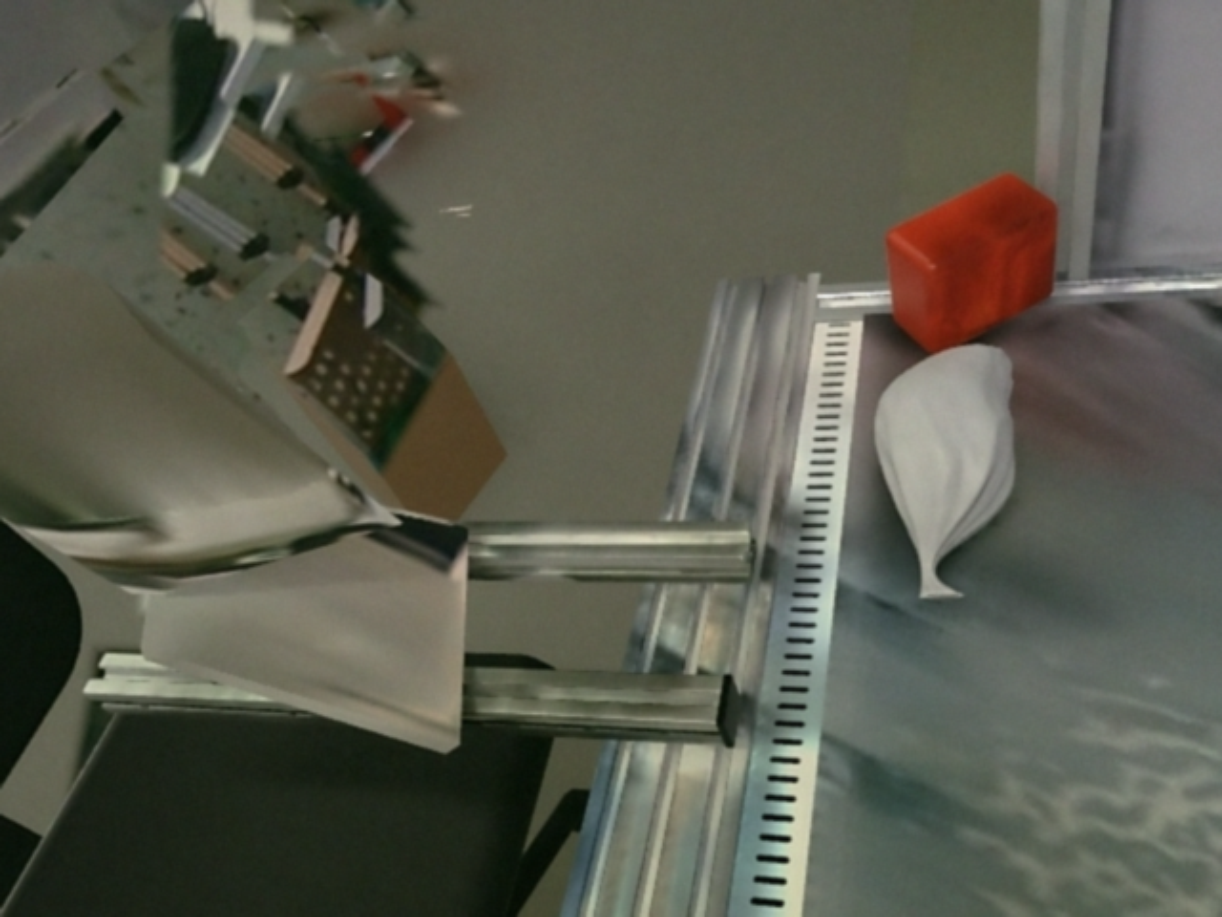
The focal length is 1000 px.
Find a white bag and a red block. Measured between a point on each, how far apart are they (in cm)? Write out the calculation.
White bag: pixel (927, 423), depth ≈ 62.1 cm
Red block: pixel (946, 264), depth ≈ 68.0 cm
Difference across the image ≈ 11.3 cm
Depth difference = 68.0 - 62.1 = 5.9 cm
Straight-line distance = √(difference across the image² + depth difference²) = √(11.3² + 5.9²) = 12.7 cm
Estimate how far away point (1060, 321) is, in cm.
74.0
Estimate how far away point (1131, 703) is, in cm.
54.0
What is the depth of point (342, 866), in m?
0.831
